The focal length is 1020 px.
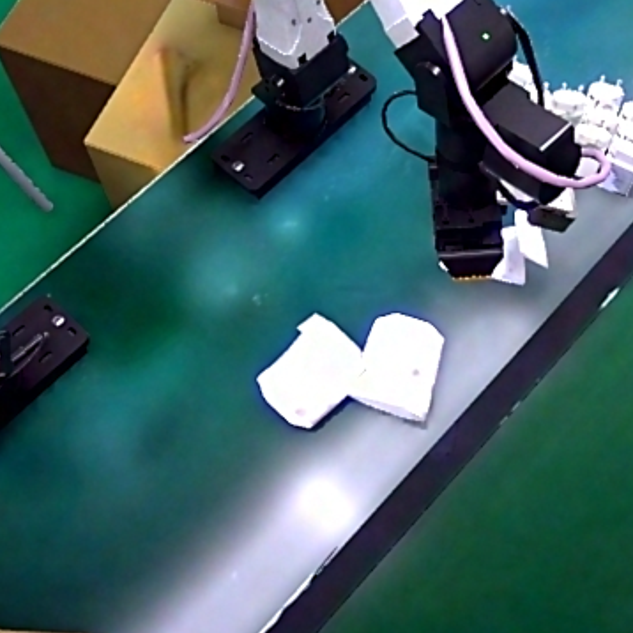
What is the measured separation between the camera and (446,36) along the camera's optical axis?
0.749 metres

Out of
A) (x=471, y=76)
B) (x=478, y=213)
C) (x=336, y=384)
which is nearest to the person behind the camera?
(x=471, y=76)

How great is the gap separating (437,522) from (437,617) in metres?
0.086

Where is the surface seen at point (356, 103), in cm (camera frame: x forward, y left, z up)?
(111.9, -4.4, 23.6)

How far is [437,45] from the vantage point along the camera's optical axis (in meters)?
0.748

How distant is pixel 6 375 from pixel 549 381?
1.688 ft

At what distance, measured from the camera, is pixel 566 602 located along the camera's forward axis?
0.921 metres

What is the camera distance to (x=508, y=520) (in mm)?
953

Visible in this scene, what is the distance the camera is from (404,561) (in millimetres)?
942

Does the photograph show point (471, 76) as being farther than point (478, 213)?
No

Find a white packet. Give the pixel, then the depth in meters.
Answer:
(297, 396), 0.987 meters

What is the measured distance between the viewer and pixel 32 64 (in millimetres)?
1694

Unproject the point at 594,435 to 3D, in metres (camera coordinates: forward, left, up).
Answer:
(0.984, -0.274, -0.118)

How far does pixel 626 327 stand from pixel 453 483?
24.8cm

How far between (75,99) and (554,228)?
1074mm

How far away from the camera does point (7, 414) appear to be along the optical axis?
99.1cm

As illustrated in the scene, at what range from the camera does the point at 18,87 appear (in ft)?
5.860

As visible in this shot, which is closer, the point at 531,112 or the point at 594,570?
the point at 531,112
